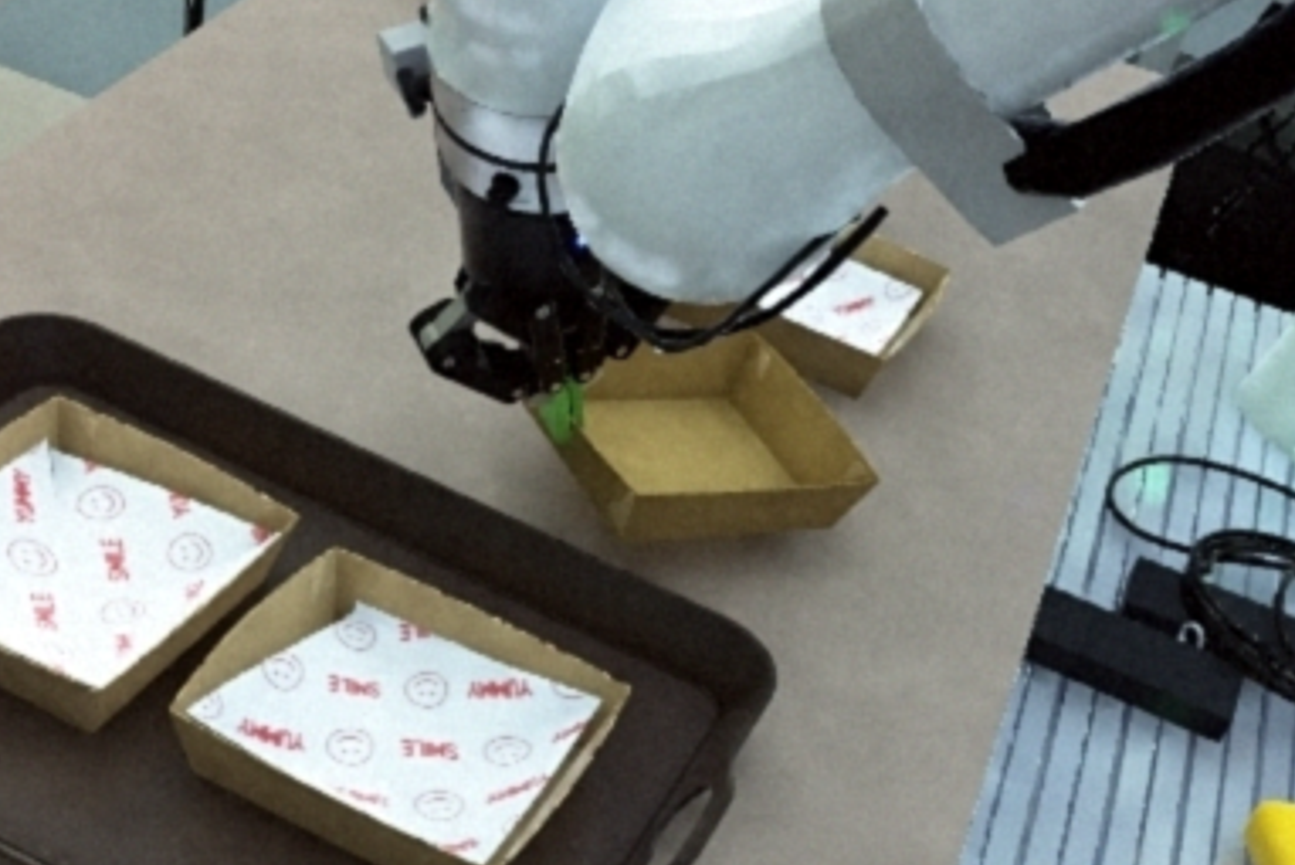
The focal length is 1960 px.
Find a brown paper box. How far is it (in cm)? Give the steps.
Position in the image: (310, 805)
Edges: (227, 636), (559, 803)
Span in the image = sqrt((559 - 227)^2 + (803 - 636)^2) = 372 px
Physical span ≈ 14.7 cm
Distance = focal length * physical span / span in the image = 1960 * 14.7 / 372 = 77.5 cm
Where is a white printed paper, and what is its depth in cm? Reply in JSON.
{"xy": [49, 551], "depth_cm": 83.1}
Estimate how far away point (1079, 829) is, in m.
1.058
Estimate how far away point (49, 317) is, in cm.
91.3
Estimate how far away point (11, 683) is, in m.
0.765
